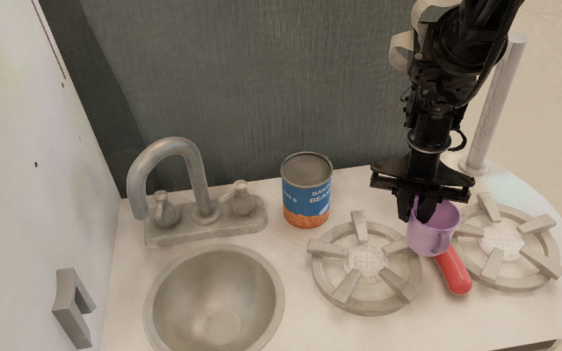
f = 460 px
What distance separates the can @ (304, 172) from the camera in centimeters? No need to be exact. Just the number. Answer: 56
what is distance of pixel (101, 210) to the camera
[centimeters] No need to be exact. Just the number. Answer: 55
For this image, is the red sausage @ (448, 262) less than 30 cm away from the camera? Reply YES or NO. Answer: NO
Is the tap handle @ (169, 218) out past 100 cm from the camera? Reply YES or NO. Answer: NO
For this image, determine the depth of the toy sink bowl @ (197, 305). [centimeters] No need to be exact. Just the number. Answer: 58
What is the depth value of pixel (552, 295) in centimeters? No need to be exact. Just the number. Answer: 51
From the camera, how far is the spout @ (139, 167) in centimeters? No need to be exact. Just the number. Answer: 47
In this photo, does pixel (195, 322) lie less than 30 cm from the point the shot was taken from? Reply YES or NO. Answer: NO
